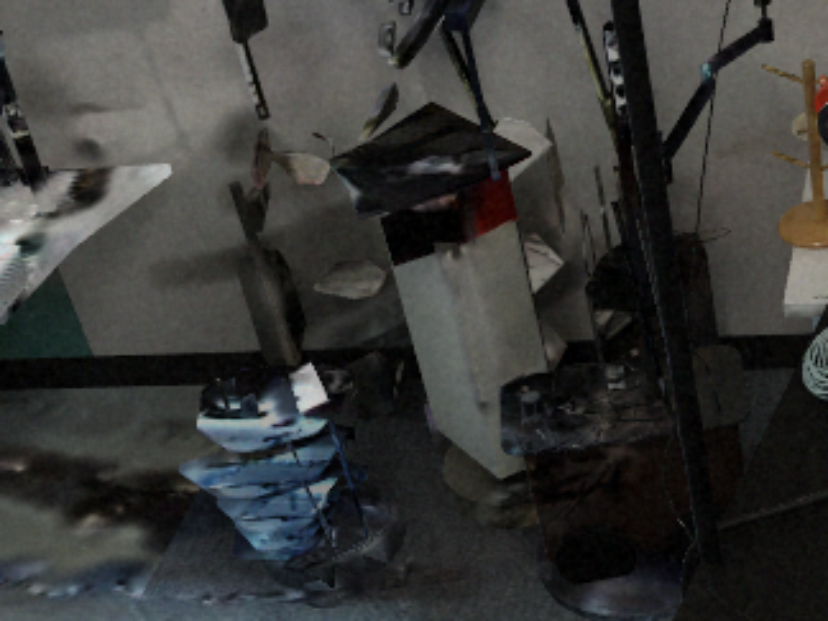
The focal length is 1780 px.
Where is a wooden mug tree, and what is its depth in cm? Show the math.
Pixel: (798, 223)
Edges: (806, 58), (823, 247)
Size in pixels = √((823 - 806)² + (247 - 58)²) = 190 px
Actual size ≈ 36.1 cm
Distance = focal length × actual size / size in pixels = 1780 × 36.1 / 190 = 338.2 cm
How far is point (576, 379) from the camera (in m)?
3.73
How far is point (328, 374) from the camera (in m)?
3.76
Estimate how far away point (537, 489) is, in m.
3.64
